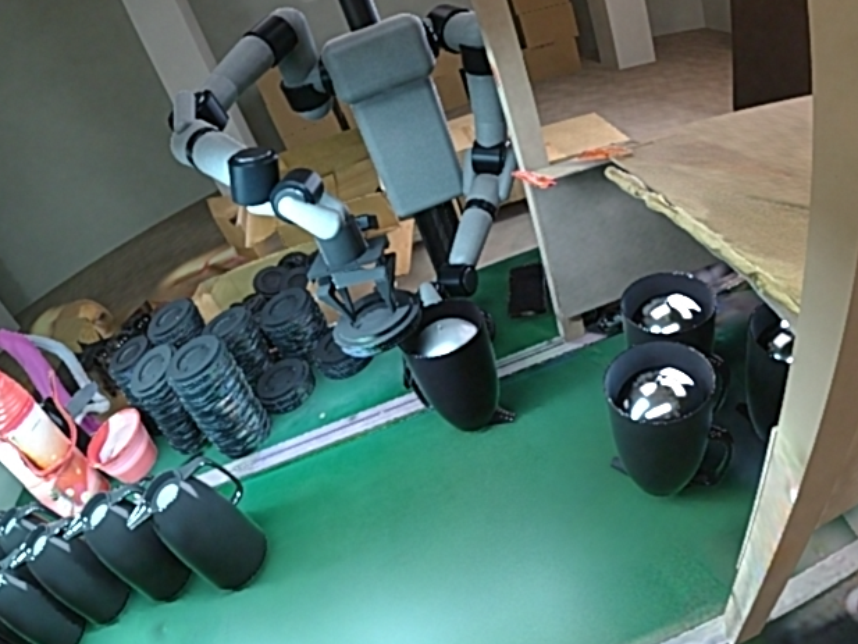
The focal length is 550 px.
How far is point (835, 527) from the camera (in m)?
0.56
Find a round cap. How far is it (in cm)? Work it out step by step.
Pixel: (387, 330)
Opposite edges: (338, 342), (418, 301)
Span in the image = sqrt((418 - 338)^2 + (342 - 301)^2) = 90 px
Actual span: about 12.3 cm
Depth = focal length * actual span / span in the image = 550 * 12.3 / 90 = 75.2 cm
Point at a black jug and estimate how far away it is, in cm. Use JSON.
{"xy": [666, 412], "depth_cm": 56.9}
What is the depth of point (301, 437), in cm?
96.9
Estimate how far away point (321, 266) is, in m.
0.67
